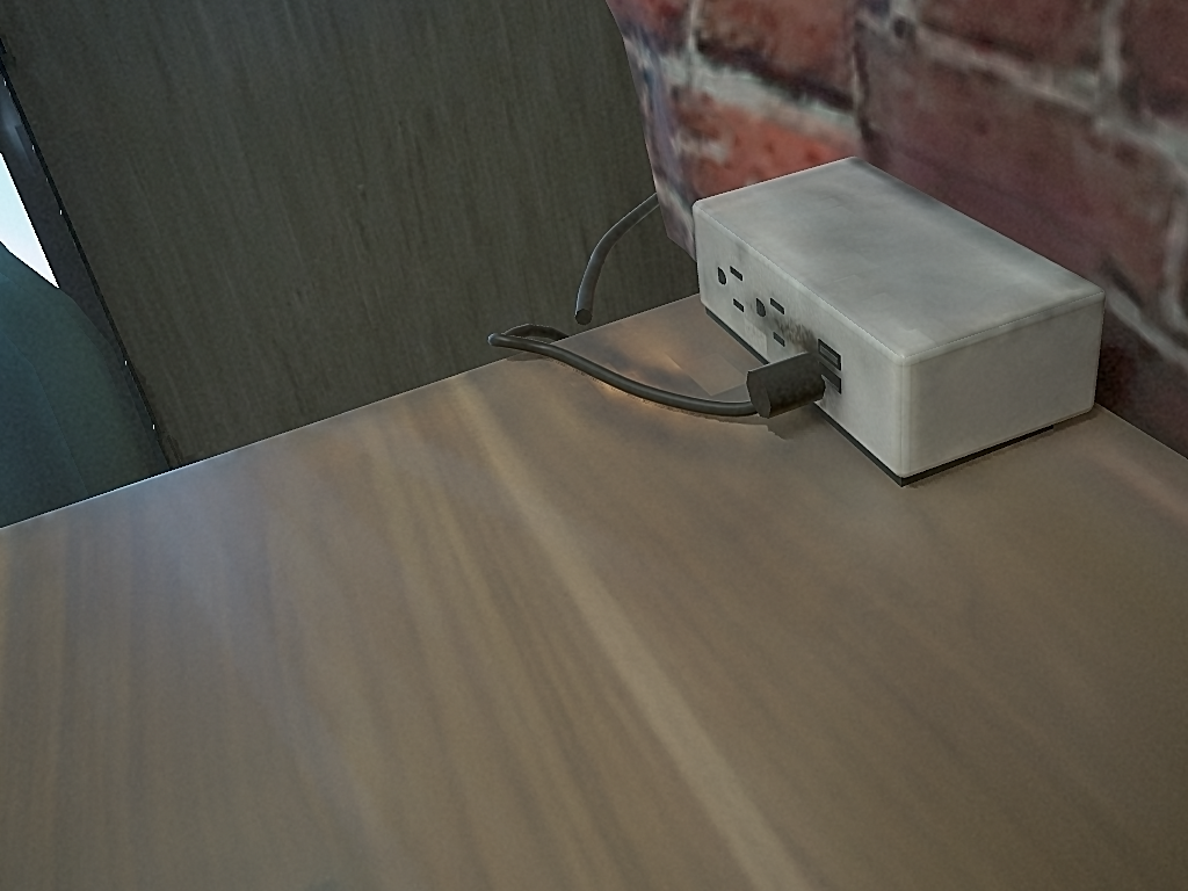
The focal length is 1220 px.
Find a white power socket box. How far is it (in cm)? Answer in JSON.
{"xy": [999, 324], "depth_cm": 35.1}
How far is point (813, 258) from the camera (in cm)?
40.1
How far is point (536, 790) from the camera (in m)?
0.296
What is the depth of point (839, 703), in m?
0.304
